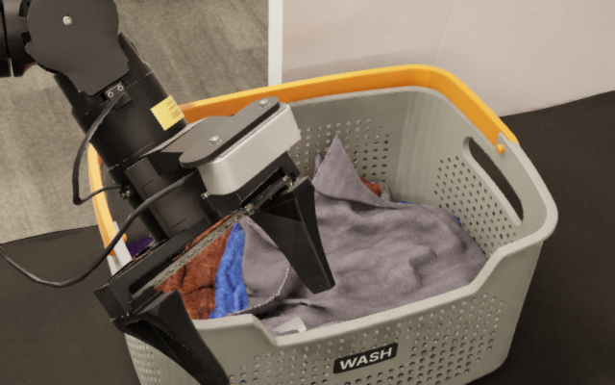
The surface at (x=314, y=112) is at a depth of 1.2 m.
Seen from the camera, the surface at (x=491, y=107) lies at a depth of 1.5 m.
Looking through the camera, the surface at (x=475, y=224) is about 1.3 m away.
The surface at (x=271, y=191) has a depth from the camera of 0.8 m.
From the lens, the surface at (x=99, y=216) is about 1.1 m away.
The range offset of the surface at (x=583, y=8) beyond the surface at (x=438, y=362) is 0.3 m.
